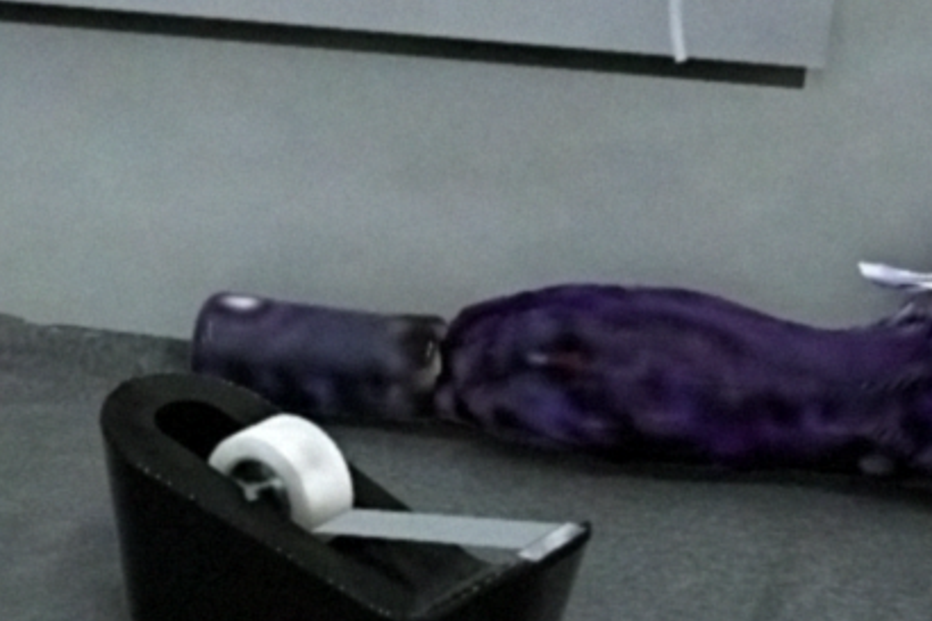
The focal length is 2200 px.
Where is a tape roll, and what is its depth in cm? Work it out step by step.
Pixel: (308, 458)
Edges: (234, 435), (352, 502)
Size in pixels = sqrt((352 - 234)^2 + (502 - 435)^2) = 136 px
Actual size: about 4.0 cm
Depth = focal length * actual size / size in pixels = 2200 * 4.0 / 136 = 64.7 cm
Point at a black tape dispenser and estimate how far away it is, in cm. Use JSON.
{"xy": [323, 617], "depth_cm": 62.4}
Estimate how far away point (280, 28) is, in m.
0.817
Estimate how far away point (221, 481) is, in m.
0.642
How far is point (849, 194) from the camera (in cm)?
81.9
